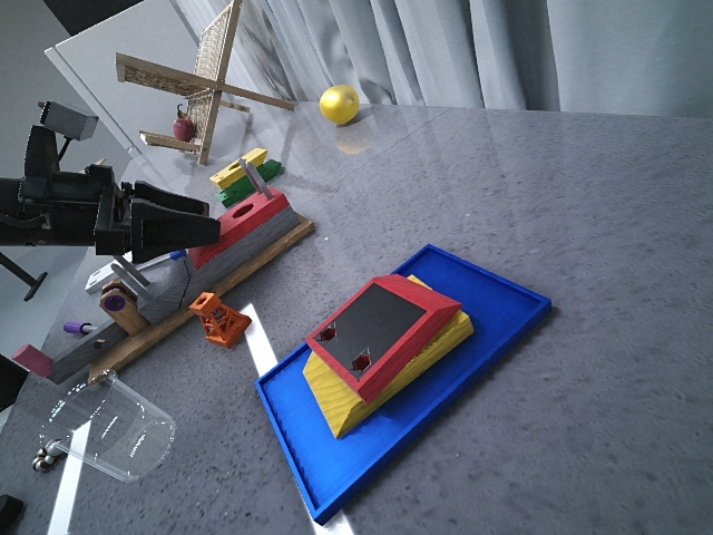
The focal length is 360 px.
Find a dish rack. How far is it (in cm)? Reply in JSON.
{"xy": [212, 85], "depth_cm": 85.1}
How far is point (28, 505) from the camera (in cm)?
25.8
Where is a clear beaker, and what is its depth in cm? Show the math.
Position in the image: (126, 451)
Edge pixels: (64, 397), (153, 470)
Size in the image = √((153 - 64)² + (470 - 397)²) = 115 px
Real size ≈ 7.2 cm
Depth = focal length × real size / size in the image = 360 × 7.2 / 115 = 22.5 cm
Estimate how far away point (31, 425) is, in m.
0.337
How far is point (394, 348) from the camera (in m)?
0.183
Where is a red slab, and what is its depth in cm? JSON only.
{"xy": [367, 365], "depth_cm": 19.4}
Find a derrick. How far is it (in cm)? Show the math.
Position in the image: (226, 329)
Edge pixels: (195, 301), (239, 337)
Size in the image = √((239 - 195)² + (337 - 301)²) = 57 px
Real size ≈ 4.5 cm
Depth = focal length × real size / size in the image = 360 × 4.5 / 57 = 28.4 cm
